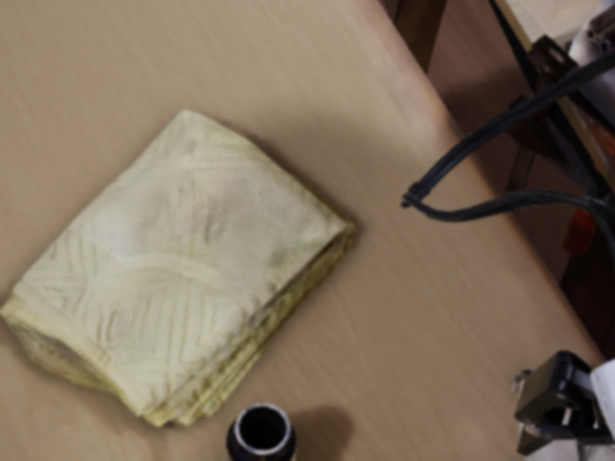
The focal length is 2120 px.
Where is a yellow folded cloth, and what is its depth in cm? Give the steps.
Location: (113, 281)
Edges: (83, 387), (270, 159)
Apparent size = √((270 − 83)² + (387 − 159)²) = 295 px
True size ≈ 21.0 cm
Distance = focal length × true size ÷ apparent size = 2120 × 21.0 ÷ 295 = 150.9 cm
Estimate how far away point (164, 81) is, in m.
1.602
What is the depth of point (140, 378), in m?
1.450
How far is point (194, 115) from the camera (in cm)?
155.6
